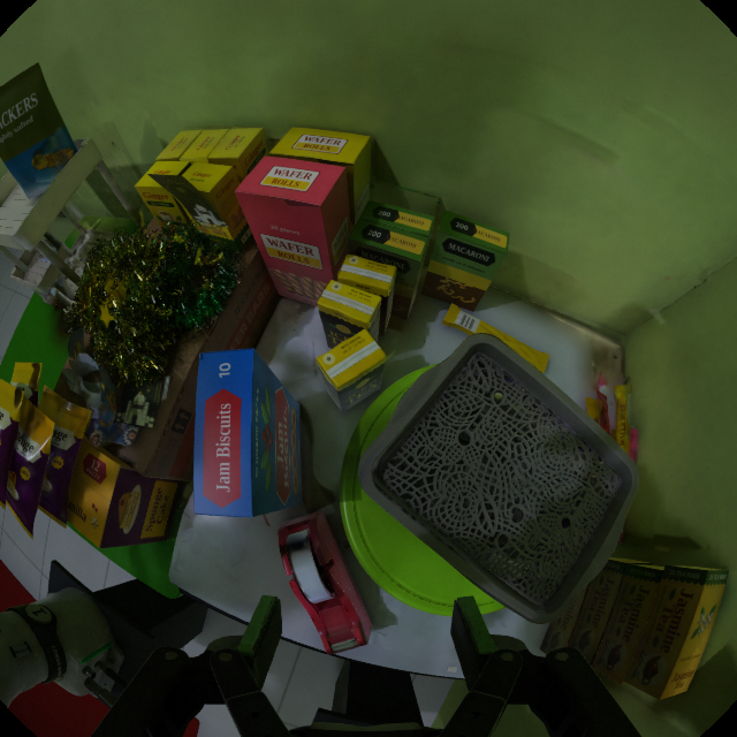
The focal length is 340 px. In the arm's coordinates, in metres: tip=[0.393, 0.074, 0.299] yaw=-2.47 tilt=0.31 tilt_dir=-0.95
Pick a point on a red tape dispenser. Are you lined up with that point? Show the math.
Red tape dispenser: at (341, 629)
Going straight down, the gripper lands at: (364, 536)
Offset right in the image ≈ -0.027 m
Offset up in the image ≈ -0.123 m
Image right, in the arm's axes = (cos(yaw), sin(yaw)) = (cos(-2.47), sin(-2.47)) = (-0.783, -0.622)
Image up, in the arm's axes = (-sin(yaw), cos(yaw)) = (0.622, -0.783)
Move = offset right × image right + offset up × image up = -0.027 × (-0.783, -0.622) + (-0.123) × (0.622, -0.783) = (-0.055, 0.113) m
Goal = tip + move = (0.393, 0.074) + (-0.055, 0.113) = (0.338, 0.187) m
Distance to move = √((-0.055)² + 0.113²) = 0.126 m
Lined up (within 0.02 m)? 0.126 ≥ 0.02, so no
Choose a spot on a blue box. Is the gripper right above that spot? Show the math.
Blue box: at (244, 428)
Going straight down, the gripper lands at: (364, 536)
Offset right in the image ≈ -0.093 m
Offset up in the image ≈ 0.098 m
Image right, in the arm's axes = (cos(yaw), sin(yaw)) = (cos(-2.47), sin(-2.47)) = (-0.783, -0.622)
Image up, in the arm's axes = (-sin(yaw), cos(yaw)) = (0.622, -0.783)
Move = offset right × image right + offset up × image up = -0.093 × (-0.783, -0.622) + 0.098 × (0.622, -0.783) = (0.134, -0.019) m
Goal = tip + move = (0.393, 0.074) + (0.134, -0.019) = (0.527, 0.055) m
Distance to move = √(0.134² + (-0.019)²) = 0.135 m
Lined up (within 0.02 m)? 0.135 ≥ 0.02, so no
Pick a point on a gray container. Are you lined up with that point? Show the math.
Gray container: at (407, 415)
Going straight down, the gripper lands at: (364, 536)
Offset right in the image ≈ 0.034 m
Offset up in the image ≈ 0.116 m
Image right, in the arm's axes = (cos(yaw), sin(yaw)) = (cos(-2.47), sin(-2.47)) = (-0.783, -0.622)
Image up, in the arm's axes = (-sin(yaw), cos(yaw)) = (0.622, -0.783)
Move = offset right × image right + offset up × image up = 0.034 × (-0.783, -0.622) + 0.116 × (0.622, -0.783) = (0.046, -0.112) m
Goal = tip + move = (0.393, 0.074) + (0.046, -0.112) = (0.439, -0.038) m
Distance to move = √(0.046² + (-0.112)²) = 0.121 m
Lined up (within 0.02 m)? 0.121 ≥ 0.02, so no
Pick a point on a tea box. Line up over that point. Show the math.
Tea box: at (681, 590)
Going straight down, the gripper lands at: (364, 536)
Offset right in the image ≈ 0.309 m
Offset up in the image ≈ -0.085 m
Image right, in the arm's axes = (cos(yaw), sin(yaw)) = (cos(-2.47), sin(-2.47)) = (-0.783, -0.622)
Image up, in the arm's axes = (-sin(yaw), cos(yaw)) = (0.622, -0.783)
Move = offset right × image right + offset up × image up = 0.309 × (-0.783, -0.622) + (-0.085) × (0.622, -0.783) = (-0.295, -0.126) m
Goal = tip + move = (0.393, 0.074) + (-0.295, -0.126) = (0.098, -0.052) m
Distance to move = √((-0.295)² + (-0.126)²) = 0.321 m
Already lined up (within 0.02 m)? 0.321 ≥ 0.02, so no
